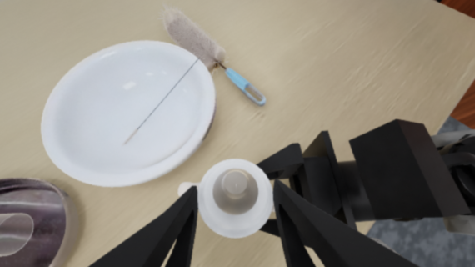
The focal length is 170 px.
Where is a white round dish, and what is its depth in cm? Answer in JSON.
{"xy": [83, 140], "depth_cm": 21.3}
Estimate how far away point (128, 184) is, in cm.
16.8
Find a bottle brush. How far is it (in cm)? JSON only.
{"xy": [204, 49], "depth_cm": 26.5}
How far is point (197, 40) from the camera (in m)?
0.27
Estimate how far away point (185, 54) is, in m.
0.23
